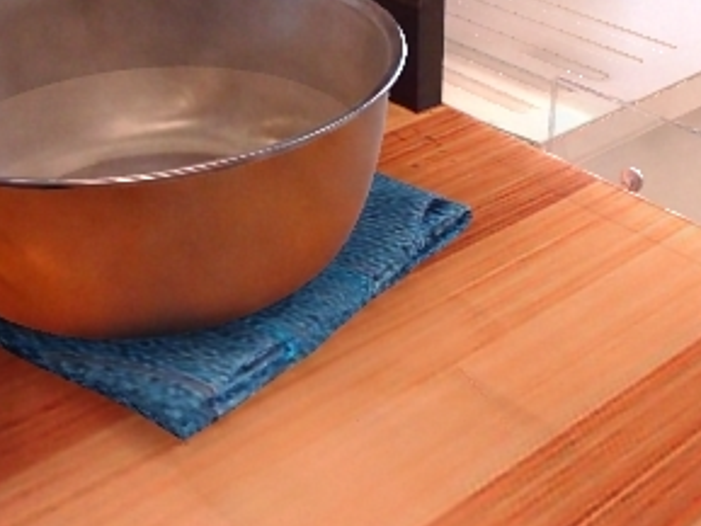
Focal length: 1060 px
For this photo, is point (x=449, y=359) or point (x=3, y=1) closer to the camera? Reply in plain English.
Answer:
Point (x=449, y=359) is the nearer one.
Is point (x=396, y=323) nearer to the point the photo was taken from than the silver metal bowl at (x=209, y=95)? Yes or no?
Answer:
Yes.
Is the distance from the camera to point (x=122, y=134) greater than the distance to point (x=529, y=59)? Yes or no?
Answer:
No.
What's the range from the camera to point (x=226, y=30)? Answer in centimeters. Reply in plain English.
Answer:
Maybe 28.6 centimeters.
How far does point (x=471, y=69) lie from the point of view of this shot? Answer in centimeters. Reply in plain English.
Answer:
Looks like 35.7 centimeters.
